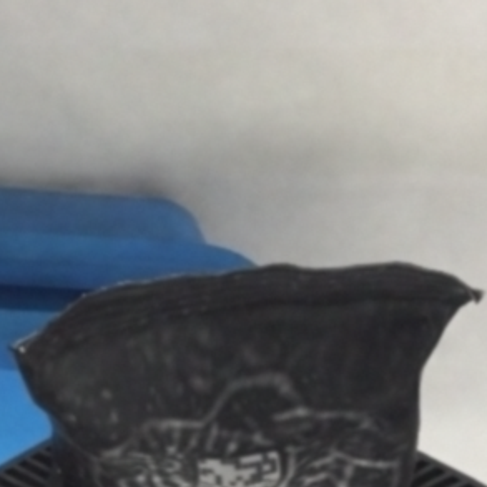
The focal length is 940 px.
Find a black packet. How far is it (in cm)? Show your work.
Position in the image: (163, 429)
Endpoints: (28, 395), (420, 395)
Apparent size = 420 - 28 = 392 px
Actual size ≈ 6.8 cm
Depth = focal length * actual size / apparent size = 940 * 6.8 / 392 = 16.3 cm
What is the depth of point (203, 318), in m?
0.168
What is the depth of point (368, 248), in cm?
35.6
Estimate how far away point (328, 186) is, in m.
0.343
